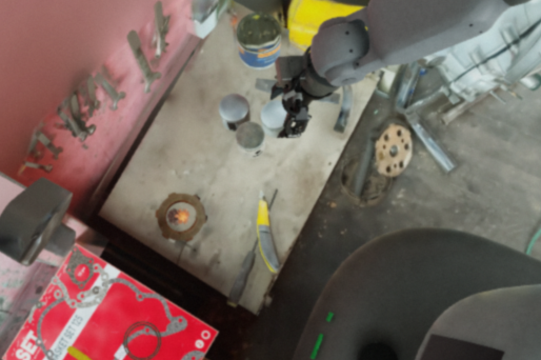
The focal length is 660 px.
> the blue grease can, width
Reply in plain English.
0.09m wide.
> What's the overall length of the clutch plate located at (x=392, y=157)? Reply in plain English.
I'd say 0.12m.
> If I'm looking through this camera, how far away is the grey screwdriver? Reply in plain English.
Maybe 1.20m.
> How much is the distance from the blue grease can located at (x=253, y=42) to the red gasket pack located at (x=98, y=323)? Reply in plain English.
~0.60m
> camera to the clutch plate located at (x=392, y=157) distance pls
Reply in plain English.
Somewhere near 1.38m.
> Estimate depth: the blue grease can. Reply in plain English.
About 1.30m.
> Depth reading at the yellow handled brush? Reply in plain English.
The depth is 1.13m.
